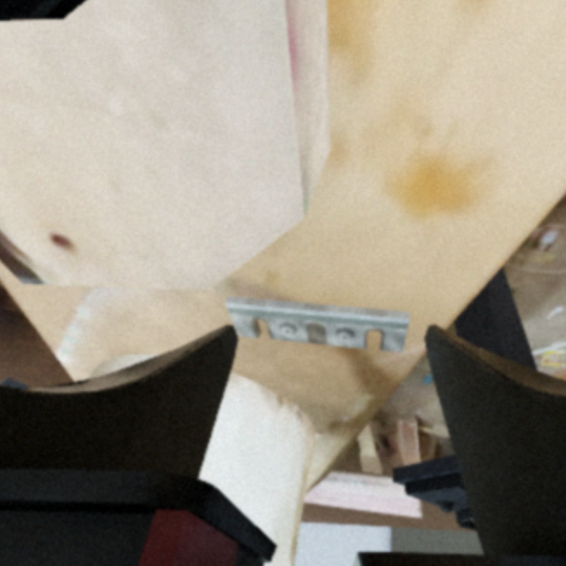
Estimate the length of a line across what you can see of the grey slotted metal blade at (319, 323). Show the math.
True size ≈ 8.4 cm
Edges: (230, 314), (406, 332)
Size in the image = √((406 - 230)² + (332 - 314)²) = 177 px
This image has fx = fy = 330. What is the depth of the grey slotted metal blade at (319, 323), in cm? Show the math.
Depth = focal length × true size / size in the image = 330 × 8.4 / 177 = 15.7 cm
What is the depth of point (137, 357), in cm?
21.3
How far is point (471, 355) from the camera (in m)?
0.103
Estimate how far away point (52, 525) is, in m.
0.028
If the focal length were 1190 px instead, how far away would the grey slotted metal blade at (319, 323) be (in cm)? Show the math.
Depth = focal length × true size / size in the image = 1190 × 8.4 / 177 = 56.5 cm
